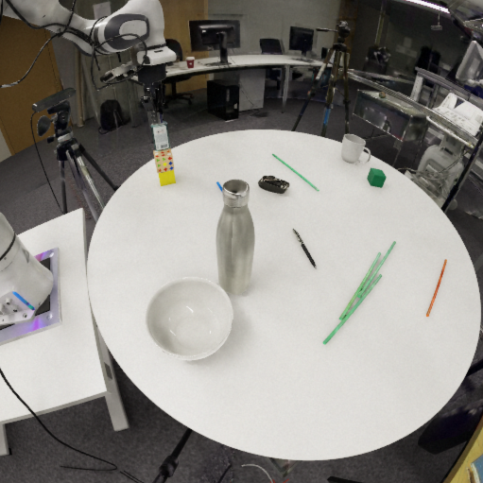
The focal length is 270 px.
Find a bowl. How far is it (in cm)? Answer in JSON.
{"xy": [196, 319], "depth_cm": 51.6}
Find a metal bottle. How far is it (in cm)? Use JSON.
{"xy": [231, 259], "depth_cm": 45.4}
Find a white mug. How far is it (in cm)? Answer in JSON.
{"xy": [348, 151], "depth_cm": 87.3}
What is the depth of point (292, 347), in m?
0.490
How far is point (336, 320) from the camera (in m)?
0.523
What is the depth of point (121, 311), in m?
0.530
